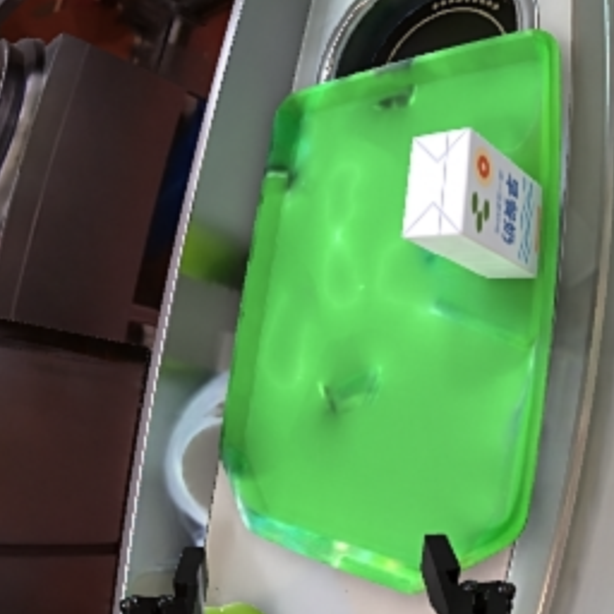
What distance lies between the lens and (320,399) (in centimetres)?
50.0

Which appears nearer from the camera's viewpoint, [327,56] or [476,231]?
[476,231]

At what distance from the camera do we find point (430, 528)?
406 millimetres

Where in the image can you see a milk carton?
(459, 217)

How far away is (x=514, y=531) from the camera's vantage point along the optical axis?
34.9cm

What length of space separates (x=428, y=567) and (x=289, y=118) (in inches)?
19.12

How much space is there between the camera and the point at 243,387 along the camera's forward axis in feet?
1.83

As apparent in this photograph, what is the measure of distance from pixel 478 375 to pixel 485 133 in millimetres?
178

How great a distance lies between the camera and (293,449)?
50.9 cm

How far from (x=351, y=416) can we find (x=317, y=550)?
108 millimetres

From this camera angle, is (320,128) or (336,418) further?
(320,128)

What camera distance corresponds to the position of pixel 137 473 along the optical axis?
0.52 m

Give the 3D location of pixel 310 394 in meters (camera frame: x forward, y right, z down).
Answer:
(0.508, 0.003, 0.072)

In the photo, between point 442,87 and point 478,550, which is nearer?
point 478,550

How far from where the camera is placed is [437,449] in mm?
416

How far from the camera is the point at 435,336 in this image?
0.43 metres

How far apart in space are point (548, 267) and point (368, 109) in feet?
0.78

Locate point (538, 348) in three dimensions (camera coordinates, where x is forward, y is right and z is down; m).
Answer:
(0.363, 0.142, 0.027)
